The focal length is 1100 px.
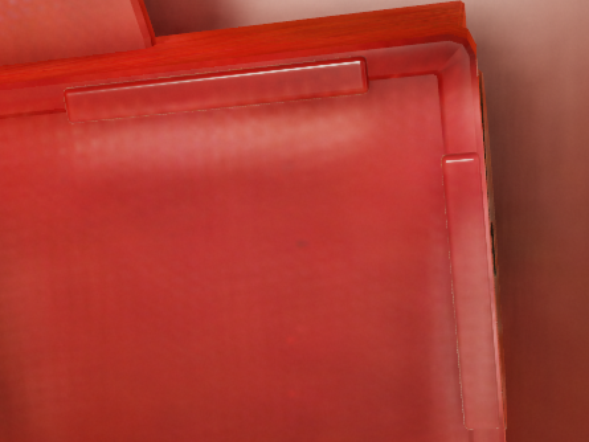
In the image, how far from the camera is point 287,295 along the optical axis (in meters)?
0.08

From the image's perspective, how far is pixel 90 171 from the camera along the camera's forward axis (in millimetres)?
81

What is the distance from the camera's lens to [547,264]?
0.12 m

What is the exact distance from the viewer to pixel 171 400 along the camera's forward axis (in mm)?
87

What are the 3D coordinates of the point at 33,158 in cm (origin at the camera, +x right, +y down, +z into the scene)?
(-2.0, -0.5, 8.2)

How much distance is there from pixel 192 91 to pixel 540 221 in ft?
0.19

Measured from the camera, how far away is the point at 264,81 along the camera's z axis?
76 millimetres

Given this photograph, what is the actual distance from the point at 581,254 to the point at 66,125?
66 mm

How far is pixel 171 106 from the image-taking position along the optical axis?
7.7 centimetres

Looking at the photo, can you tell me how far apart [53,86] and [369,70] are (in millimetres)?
23

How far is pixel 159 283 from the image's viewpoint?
0.08 m

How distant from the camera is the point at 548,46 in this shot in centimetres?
11.7

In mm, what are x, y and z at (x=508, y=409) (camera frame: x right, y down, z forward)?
(25, 22, 131)

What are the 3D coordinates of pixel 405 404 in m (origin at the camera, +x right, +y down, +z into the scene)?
(0.008, 0.014, 0.083)

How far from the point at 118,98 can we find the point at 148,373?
2.2 cm

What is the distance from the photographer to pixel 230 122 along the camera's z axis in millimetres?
78
